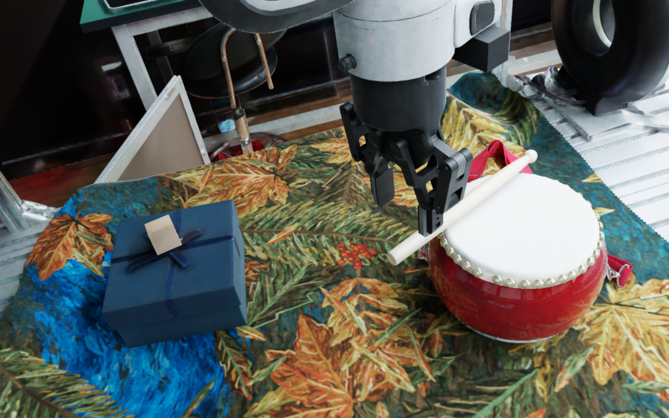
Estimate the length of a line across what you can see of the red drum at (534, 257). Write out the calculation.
Actual size ≈ 17.8 cm
Edge pixels: (456, 317), (595, 211)
Apparent size = sqrt((595 - 456)^2 + (317 - 211)^2) = 175 px
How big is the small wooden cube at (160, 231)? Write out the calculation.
Actual size ≈ 4.2 cm
Edge pixels: (155, 219), (169, 250)
Apparent size = sqrt((169 - 155)^2 + (250 - 219)^2) = 34 px
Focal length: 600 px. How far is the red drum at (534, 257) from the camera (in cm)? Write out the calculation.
Depth = focal length * actual size / apparent size = 600 * 17.8 / 175 = 61.0 cm
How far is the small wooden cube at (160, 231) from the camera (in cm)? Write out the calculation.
Depth = focal length * actual size / apparent size = 600 * 4.2 / 34 = 74.1 cm
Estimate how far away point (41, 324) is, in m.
0.72
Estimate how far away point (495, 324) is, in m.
0.60
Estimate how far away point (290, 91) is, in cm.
244.1
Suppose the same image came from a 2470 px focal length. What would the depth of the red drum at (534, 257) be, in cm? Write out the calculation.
Depth = focal length * actual size / apparent size = 2470 * 17.8 / 175 = 251.2 cm
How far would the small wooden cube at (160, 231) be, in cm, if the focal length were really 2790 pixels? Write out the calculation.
Depth = focal length * actual size / apparent size = 2790 * 4.2 / 34 = 344.6 cm
